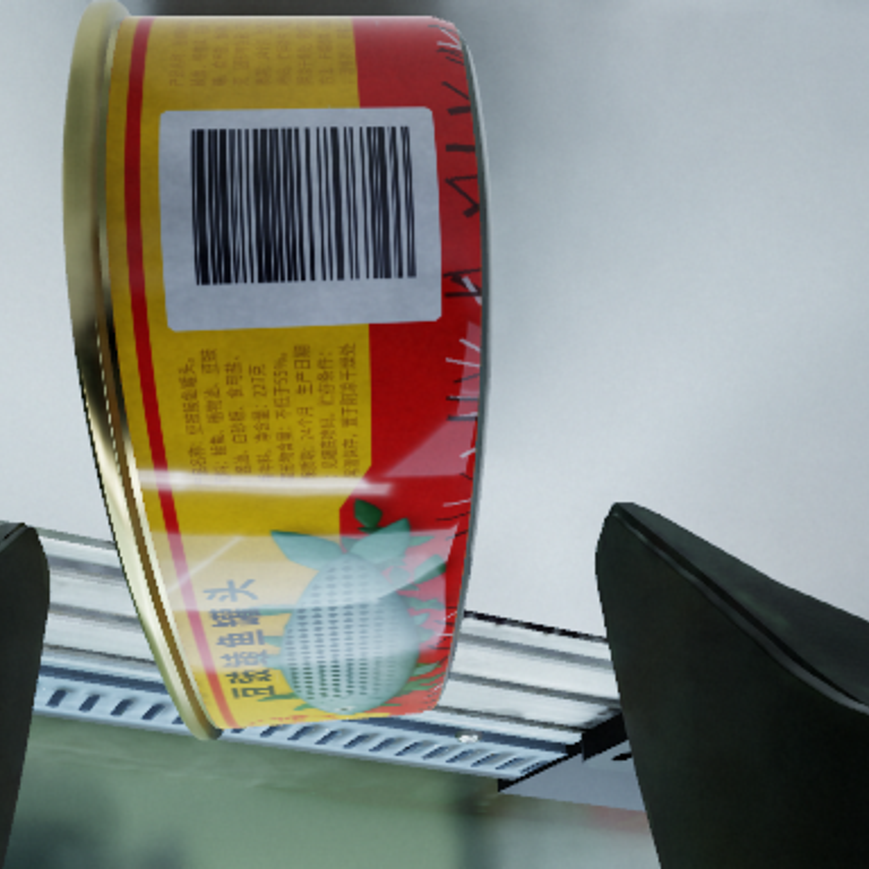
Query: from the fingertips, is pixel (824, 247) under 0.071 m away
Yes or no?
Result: no
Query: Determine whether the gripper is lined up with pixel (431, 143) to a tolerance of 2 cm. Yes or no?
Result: no
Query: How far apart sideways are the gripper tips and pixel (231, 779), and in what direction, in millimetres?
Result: left 48 mm
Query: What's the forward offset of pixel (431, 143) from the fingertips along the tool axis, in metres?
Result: roughly 0.013 m
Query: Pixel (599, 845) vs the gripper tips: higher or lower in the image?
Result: lower
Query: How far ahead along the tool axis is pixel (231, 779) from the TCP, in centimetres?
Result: roughly 11.3 cm
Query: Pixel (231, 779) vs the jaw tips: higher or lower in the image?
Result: lower
